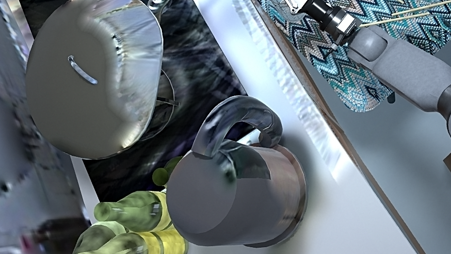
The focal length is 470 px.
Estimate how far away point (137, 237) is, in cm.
81.6
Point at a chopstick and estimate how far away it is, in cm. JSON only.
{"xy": [414, 15], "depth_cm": 125.0}
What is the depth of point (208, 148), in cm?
67.3
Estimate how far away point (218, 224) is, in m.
0.66
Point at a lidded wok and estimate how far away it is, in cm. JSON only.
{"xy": [104, 47], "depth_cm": 86.0}
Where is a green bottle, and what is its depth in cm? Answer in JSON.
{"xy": [141, 209], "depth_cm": 79.4}
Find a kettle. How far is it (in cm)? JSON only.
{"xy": [210, 190], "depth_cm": 67.0}
